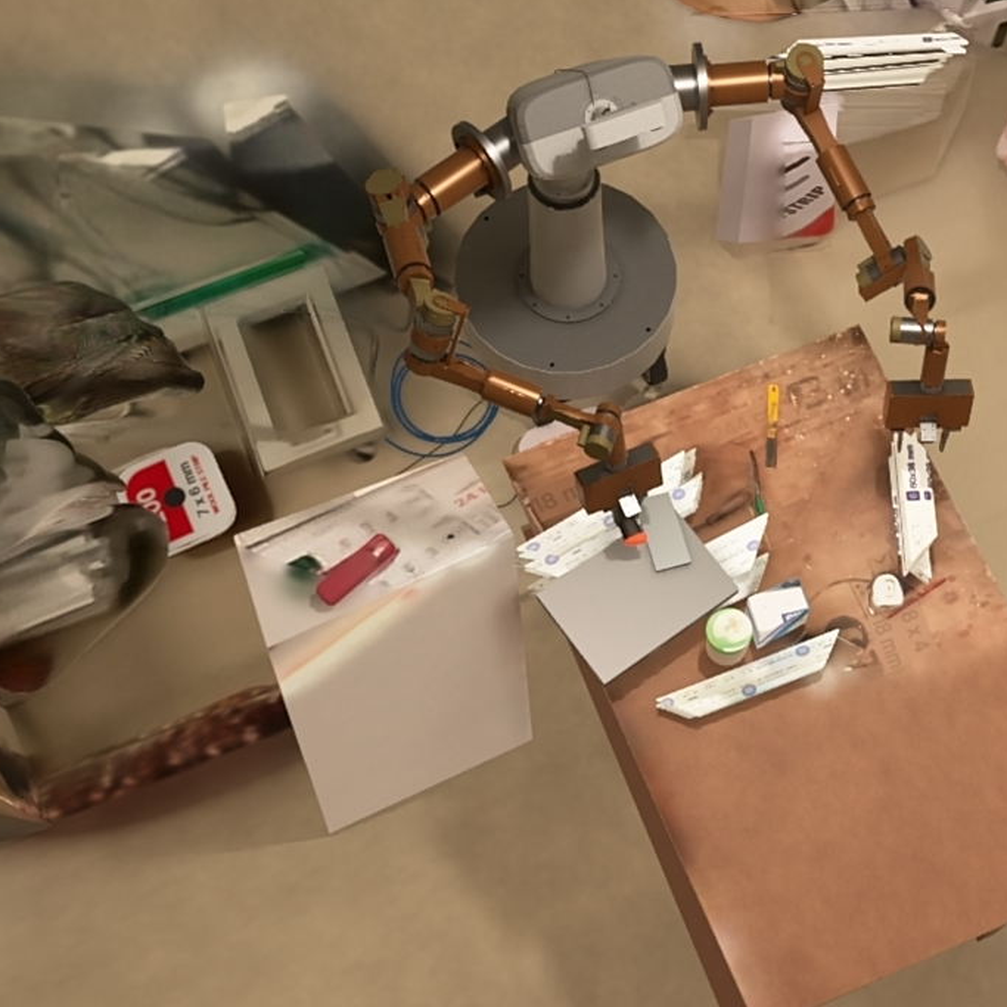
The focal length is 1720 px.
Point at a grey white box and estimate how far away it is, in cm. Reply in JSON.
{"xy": [460, 687], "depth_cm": 369.7}
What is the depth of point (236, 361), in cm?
441.3
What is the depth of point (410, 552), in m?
3.329
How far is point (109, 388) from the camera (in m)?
4.206
